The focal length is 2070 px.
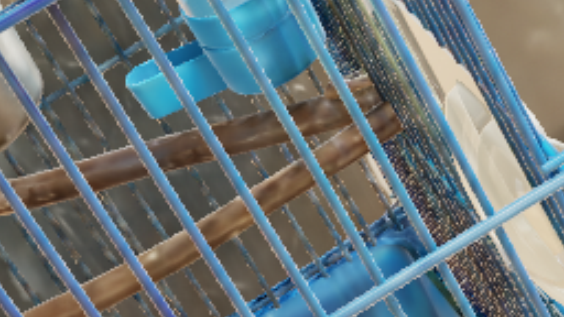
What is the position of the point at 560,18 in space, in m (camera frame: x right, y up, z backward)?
(0.158, 0.079, -1.171)

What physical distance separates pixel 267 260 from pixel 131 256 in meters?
0.721

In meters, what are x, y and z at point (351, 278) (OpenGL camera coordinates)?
(0.036, -0.062, -1.068)

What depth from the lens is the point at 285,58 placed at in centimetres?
81.1

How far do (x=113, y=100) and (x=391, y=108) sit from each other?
1.204ft

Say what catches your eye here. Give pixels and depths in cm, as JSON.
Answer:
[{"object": "blue wire cage", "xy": [540, 304], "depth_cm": 48.6}]

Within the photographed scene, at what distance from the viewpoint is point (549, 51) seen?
117.7 centimetres

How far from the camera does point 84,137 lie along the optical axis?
110.7cm

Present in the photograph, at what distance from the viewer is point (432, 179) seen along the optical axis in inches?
31.46

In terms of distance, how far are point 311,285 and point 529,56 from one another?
0.208 metres

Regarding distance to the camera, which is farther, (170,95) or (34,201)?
(34,201)

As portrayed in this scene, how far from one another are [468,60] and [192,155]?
13.49 inches

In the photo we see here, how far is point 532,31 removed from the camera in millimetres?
1168

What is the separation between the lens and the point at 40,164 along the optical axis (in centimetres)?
110.5

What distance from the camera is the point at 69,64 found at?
3.571 ft

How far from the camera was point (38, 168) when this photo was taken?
1106mm

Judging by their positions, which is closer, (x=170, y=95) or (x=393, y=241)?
(x=170, y=95)
